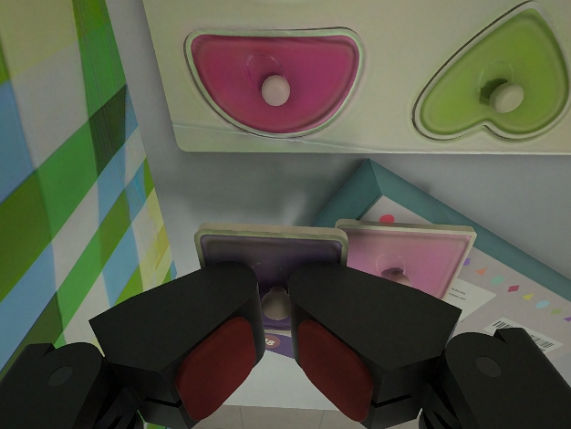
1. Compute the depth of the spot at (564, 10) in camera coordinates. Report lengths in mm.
Looks like 131 millimeters.
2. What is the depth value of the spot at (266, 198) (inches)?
I'd estimate 8.1 inches.
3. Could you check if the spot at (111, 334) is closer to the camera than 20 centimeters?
yes
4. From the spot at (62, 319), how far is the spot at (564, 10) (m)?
About 0.351 meters.
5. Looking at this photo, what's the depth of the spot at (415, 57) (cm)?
Roughly 14.4 centimeters.
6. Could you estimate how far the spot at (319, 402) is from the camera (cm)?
Maybe 40.6 centimeters.
